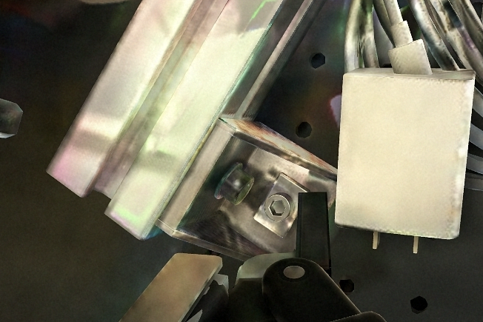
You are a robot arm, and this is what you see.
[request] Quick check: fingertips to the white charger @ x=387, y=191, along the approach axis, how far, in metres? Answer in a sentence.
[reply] The fingertips would draw even with the white charger @ x=387, y=191 after a forward move of 0.017m.
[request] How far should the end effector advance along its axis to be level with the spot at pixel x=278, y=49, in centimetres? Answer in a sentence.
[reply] Projected onto the approach axis, the distance from the fingertips to the spot at pixel x=278, y=49 comes to 5.1cm.
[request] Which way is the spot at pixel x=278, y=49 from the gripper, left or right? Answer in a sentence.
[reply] The spot at pixel x=278, y=49 is positioned to the gripper's left.
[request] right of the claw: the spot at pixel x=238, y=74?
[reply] No
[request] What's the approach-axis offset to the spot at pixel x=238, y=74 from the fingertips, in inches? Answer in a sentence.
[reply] The approach depth from the fingertips to the spot at pixel x=238, y=74 is about 1.0in.
